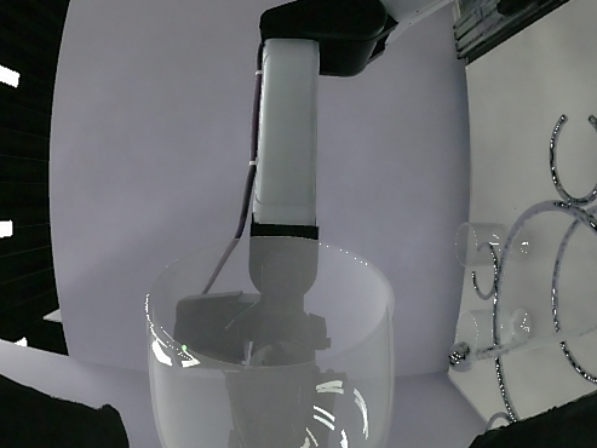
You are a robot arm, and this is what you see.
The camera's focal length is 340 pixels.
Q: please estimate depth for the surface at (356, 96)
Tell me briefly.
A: Roughly 655 mm from the viewpoint.
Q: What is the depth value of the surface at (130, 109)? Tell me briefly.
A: Looks like 628 mm.
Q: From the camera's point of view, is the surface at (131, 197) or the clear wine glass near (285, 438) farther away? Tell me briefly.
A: The surface at (131, 197).
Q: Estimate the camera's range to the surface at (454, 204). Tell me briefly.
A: About 692 mm from the camera.
